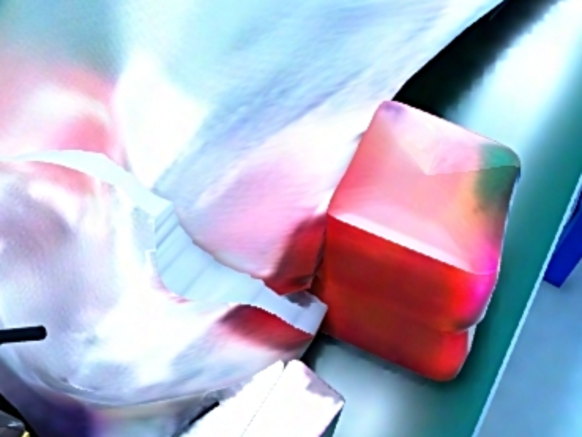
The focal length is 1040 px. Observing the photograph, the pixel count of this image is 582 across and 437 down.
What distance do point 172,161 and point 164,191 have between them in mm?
19

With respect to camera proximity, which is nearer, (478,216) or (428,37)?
(478,216)

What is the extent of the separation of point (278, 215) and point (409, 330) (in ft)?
0.367

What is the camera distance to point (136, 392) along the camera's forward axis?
1.503 feet

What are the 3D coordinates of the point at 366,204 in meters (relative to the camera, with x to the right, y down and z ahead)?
(0.042, -0.008, 0.583)

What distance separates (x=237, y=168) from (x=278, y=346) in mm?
95

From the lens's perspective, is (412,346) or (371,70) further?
(371,70)

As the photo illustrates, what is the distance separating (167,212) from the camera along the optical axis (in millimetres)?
495

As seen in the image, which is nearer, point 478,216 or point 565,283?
point 478,216

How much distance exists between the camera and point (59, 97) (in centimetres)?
57.6

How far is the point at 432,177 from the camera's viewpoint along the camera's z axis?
61.1 centimetres

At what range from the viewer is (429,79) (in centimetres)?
87.1

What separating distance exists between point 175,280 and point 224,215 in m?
0.057

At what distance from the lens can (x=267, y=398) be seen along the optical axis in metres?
0.531

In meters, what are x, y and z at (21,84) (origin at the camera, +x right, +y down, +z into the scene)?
(-0.151, -0.075, 0.574)

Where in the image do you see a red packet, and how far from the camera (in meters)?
(420, 207), 0.589 meters

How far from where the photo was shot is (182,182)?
50.7 cm

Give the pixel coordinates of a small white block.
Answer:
(294, 433)

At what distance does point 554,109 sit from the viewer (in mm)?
866
